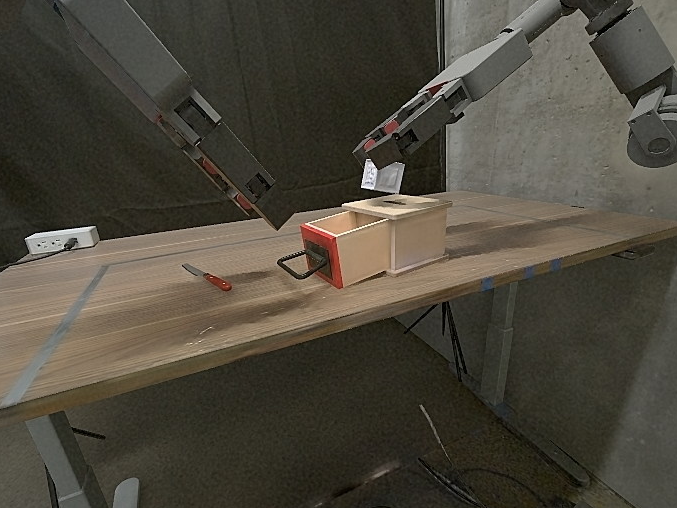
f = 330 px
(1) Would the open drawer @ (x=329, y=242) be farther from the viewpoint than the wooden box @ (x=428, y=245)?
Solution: no
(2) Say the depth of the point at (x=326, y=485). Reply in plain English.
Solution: The distance from the camera to the point at (x=326, y=485) is 111.6 cm.
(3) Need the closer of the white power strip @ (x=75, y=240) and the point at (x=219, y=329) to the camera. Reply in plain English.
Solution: Checking the white power strip @ (x=75, y=240) against the point at (x=219, y=329), the one with less depth is the point at (x=219, y=329).
